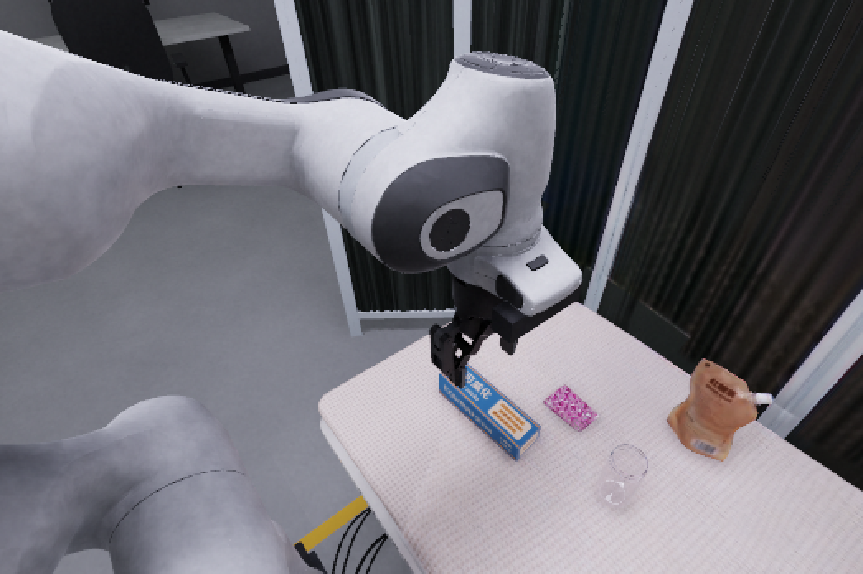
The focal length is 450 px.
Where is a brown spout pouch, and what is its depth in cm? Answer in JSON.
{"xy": [710, 431], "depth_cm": 74.5}
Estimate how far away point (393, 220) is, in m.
0.288
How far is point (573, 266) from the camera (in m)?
0.393
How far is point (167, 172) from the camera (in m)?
0.280
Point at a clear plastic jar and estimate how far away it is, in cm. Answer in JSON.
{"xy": [619, 487], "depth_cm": 67.7}
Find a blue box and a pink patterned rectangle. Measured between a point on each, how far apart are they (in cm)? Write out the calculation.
Blue box: at (499, 413), depth ≈ 81.5 cm
Pink patterned rectangle: at (563, 408), depth ≈ 85.8 cm
Difference across the image ≈ 12.7 cm
Depth difference = 85.8 - 81.5 = 4.3 cm
Total distance = sqrt(difference across the image^2 + depth difference^2) = sqrt(12.7^2 + 4.3^2) = 13.4 cm
